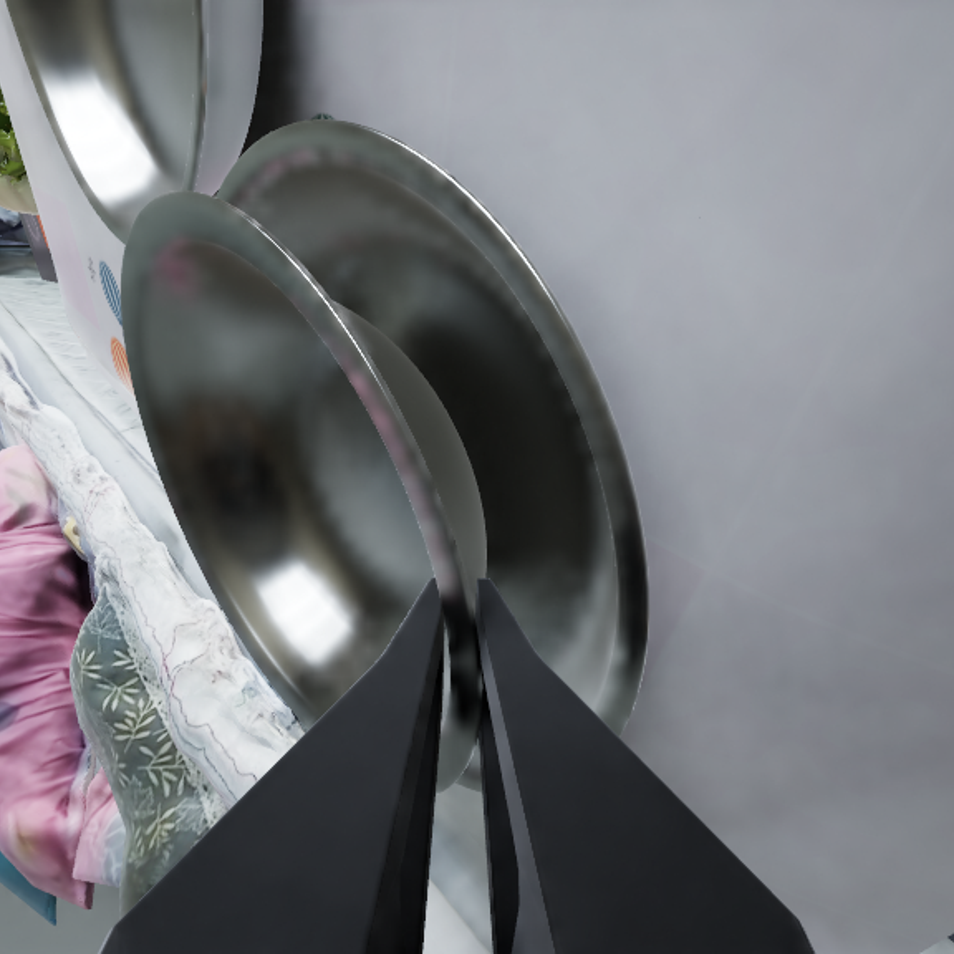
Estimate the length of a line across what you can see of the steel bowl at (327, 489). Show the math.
True size ~ 13.0 cm
Edges: (174, 190), (463, 769)
Size in pixels = sqrt((463 - 174)**2 + (769 - 190)**2) = 647 px
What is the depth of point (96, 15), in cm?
20.9
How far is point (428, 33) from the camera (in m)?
0.113
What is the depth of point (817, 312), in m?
0.081
